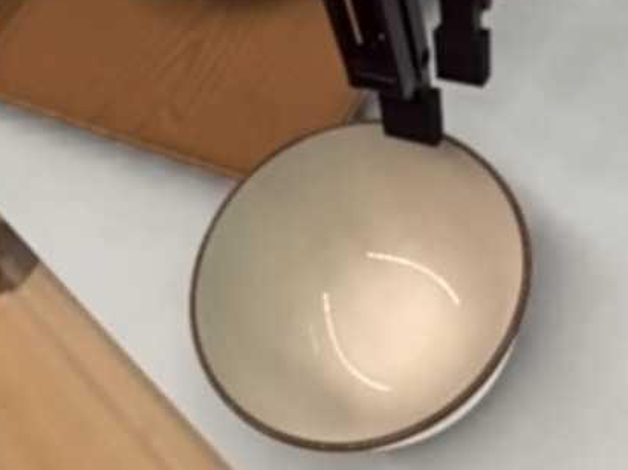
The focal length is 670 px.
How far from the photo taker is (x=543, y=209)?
270 millimetres

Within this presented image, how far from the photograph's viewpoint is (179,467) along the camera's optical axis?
0.983 ft

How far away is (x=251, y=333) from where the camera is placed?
25.1cm

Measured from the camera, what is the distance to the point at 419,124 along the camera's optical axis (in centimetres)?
20.5

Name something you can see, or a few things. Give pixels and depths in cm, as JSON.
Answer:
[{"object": "bowl", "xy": [381, 302], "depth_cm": 27.2}]

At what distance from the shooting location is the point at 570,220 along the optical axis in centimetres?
26.3

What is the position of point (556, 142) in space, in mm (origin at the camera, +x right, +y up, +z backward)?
(108, 40, -282)

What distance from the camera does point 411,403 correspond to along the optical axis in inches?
9.55

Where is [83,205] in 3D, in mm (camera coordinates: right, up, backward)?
(-113, 13, -369)

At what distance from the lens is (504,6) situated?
32.9 cm

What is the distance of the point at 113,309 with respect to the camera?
1.080 ft

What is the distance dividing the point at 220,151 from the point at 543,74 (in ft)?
0.524
